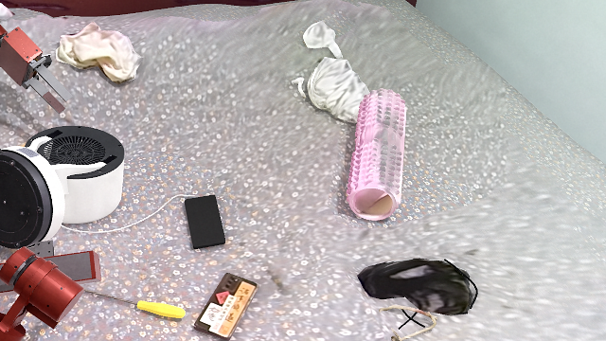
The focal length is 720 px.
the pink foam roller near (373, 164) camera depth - 1.65 meters
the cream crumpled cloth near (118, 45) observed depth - 1.85 meters
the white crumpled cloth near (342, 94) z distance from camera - 1.97 meters
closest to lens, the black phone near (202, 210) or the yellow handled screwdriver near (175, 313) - the yellow handled screwdriver
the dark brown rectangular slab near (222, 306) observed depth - 1.38 meters
